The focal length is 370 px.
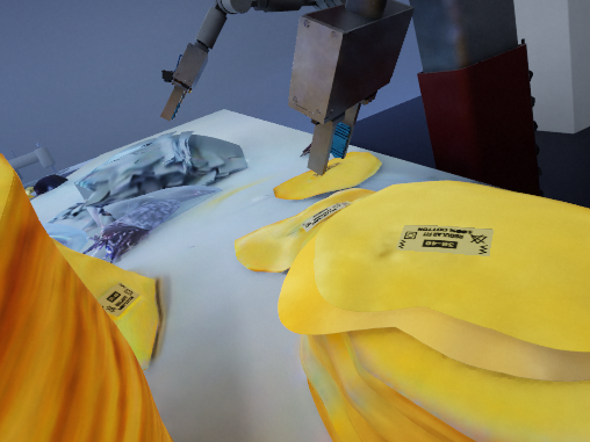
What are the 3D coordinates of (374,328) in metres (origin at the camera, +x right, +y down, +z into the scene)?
(0.039, 0.053, 0.180)

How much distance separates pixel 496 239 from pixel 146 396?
0.615 feet

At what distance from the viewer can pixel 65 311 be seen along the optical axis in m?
0.140

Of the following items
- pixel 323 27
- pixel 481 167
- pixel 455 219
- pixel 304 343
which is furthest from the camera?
pixel 481 167

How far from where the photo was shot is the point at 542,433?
0.116 metres

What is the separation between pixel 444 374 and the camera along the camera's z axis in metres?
0.144

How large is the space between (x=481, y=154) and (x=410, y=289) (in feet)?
1.777

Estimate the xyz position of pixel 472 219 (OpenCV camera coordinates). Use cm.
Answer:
(10.5, -0.1, 21.2)

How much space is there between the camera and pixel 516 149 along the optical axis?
640 millimetres

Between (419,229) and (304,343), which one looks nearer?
(419,229)

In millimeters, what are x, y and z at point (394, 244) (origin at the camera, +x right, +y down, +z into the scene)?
(60, 14, 218)

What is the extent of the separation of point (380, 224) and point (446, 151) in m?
0.530

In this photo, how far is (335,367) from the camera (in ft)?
0.623

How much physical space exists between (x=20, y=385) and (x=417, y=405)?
12.9 centimetres

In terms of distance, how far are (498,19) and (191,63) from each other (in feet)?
1.999

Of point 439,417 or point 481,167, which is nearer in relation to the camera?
point 439,417

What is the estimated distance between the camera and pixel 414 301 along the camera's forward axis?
0.570 ft

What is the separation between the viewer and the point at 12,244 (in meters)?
0.124

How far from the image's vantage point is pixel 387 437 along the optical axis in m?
0.151

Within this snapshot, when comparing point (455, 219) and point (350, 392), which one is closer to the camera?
point (350, 392)

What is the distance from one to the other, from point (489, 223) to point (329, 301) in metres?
0.102

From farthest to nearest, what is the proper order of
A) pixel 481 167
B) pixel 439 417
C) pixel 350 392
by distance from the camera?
pixel 481 167 → pixel 350 392 → pixel 439 417

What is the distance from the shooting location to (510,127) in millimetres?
623
